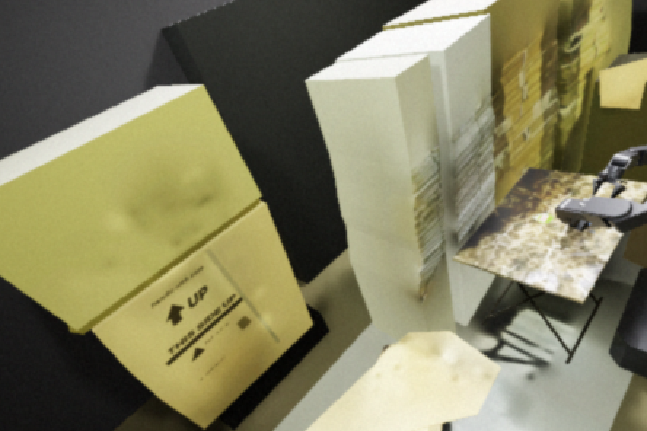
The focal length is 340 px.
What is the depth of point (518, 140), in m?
2.237
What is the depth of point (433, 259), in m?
1.760
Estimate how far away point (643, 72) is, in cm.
229.8
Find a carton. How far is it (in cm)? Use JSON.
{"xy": [153, 182], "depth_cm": 145.1}
